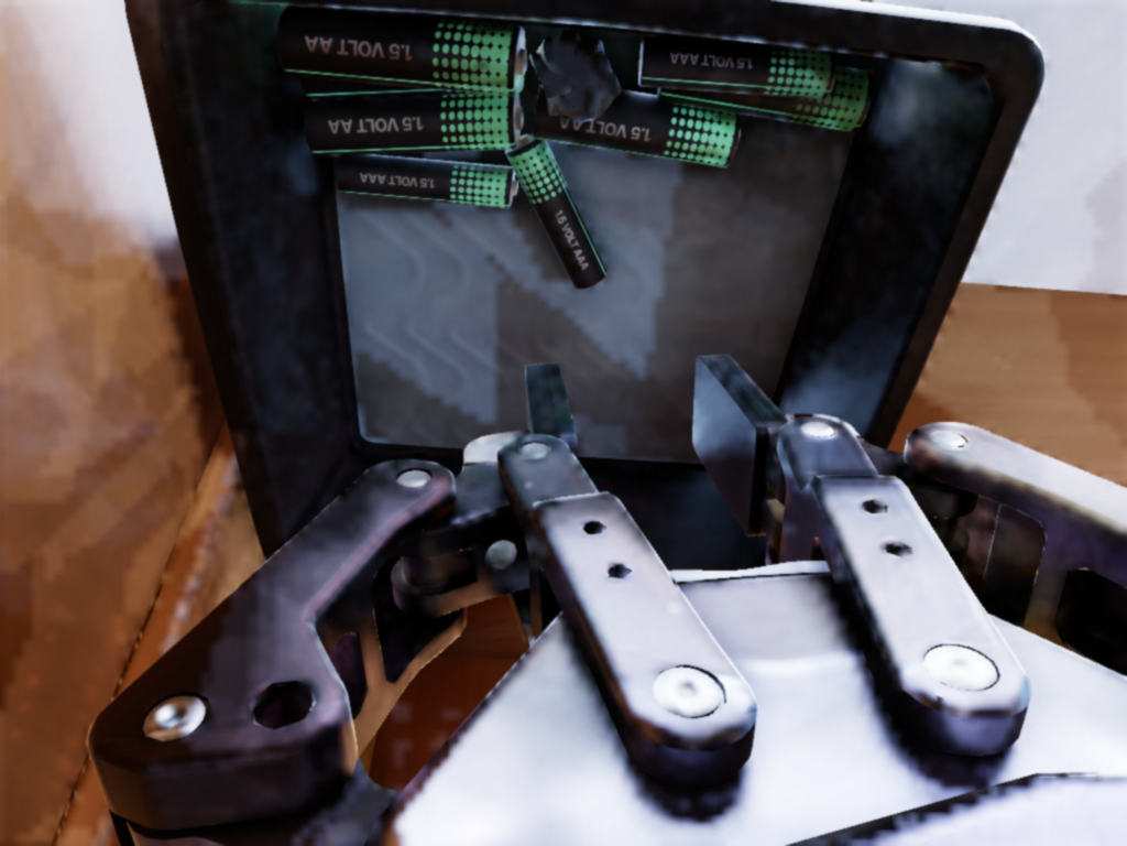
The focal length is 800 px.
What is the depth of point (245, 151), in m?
0.180
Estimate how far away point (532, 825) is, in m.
0.066
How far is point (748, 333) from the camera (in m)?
0.245
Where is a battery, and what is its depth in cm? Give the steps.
Location: (547, 175)
Opposite edges: (520, 136), (594, 285)
Span in pixels = sqrt((594 - 520)**2 + (285 - 136)**2) = 166 px
Real span ~ 4.4 cm
Depth = focal length * real span / span in pixels = 800 * 4.4 / 166 = 21.2 cm
